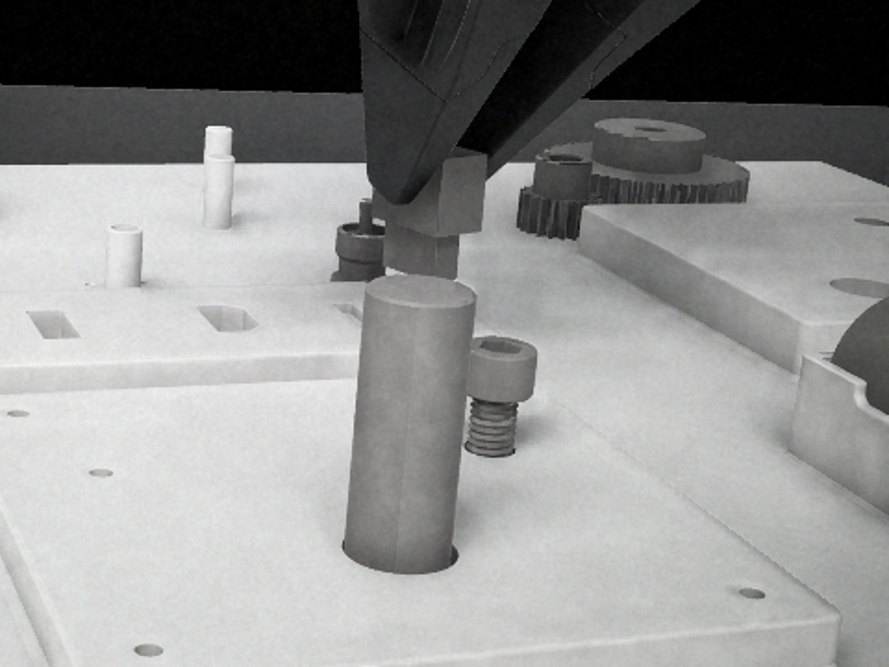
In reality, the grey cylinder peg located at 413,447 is 0.016 m wide.
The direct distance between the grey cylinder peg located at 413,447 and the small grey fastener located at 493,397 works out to 0.051 m.
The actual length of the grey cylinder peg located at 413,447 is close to 0.043 m.
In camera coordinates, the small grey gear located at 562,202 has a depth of 0.503 m.
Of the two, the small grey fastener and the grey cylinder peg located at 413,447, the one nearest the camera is the grey cylinder peg.
